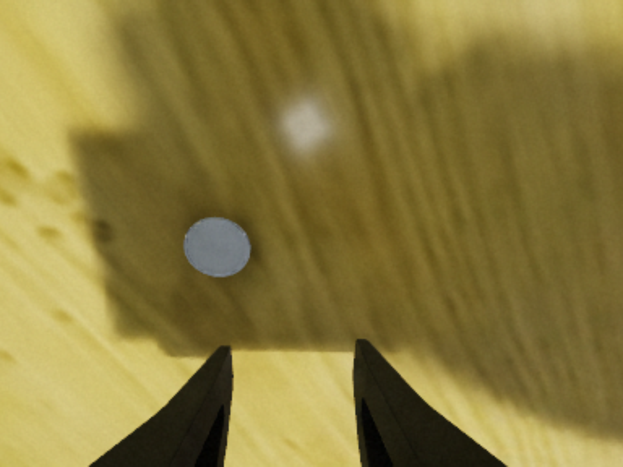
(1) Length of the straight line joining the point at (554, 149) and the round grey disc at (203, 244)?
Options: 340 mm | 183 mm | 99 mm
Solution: 99 mm
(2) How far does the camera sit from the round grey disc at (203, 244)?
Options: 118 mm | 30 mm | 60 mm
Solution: 118 mm
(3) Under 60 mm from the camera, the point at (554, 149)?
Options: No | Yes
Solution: No
